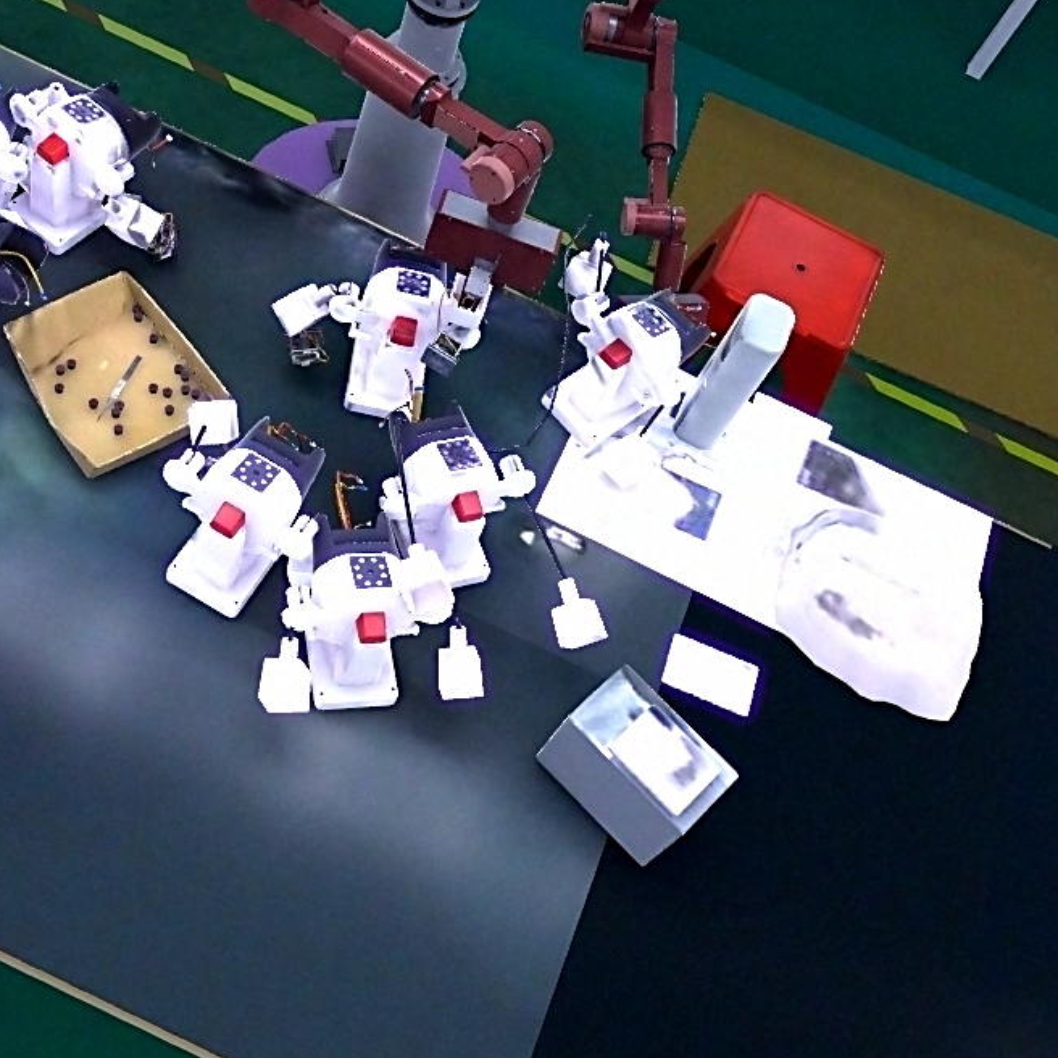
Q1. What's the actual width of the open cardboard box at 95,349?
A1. The width of the open cardboard box at 95,349 is 0.22 m.

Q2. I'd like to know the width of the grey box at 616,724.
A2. The grey box at 616,724 has a width of 0.19 m.

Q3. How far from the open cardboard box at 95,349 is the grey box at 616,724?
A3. The direct distance between the grey box at 616,724 and the open cardboard box at 95,349 works out to 0.89 m.

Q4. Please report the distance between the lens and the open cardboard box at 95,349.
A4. The depth of the open cardboard box at 95,349 is 2.03 m.

